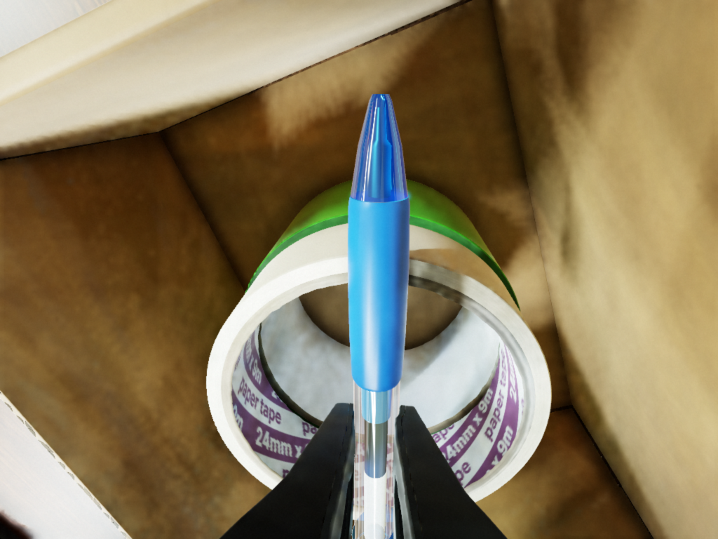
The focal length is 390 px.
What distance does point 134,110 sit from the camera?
0.316ft

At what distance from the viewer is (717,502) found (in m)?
0.087

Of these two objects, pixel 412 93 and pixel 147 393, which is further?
pixel 412 93

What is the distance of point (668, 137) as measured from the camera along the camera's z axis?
66 mm

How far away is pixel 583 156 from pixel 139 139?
0.142m

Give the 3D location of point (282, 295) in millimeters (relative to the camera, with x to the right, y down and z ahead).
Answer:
(-18, 6, 91)

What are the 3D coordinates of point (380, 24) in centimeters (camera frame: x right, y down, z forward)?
(0.6, -6.9, 11.1)

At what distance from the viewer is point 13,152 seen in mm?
90

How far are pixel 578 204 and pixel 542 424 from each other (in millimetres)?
61

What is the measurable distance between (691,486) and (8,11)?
256 millimetres

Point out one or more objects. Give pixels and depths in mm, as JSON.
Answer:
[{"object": "white tape roll", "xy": [508, 443], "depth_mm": 107}]

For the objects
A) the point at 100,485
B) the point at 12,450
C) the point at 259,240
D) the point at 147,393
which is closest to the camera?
the point at 100,485

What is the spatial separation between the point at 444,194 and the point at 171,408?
12.1cm

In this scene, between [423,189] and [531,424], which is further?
[423,189]

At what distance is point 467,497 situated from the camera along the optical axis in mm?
57

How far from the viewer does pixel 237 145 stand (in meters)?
0.152

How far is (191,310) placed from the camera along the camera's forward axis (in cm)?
14.0

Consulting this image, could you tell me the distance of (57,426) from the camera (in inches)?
3.41
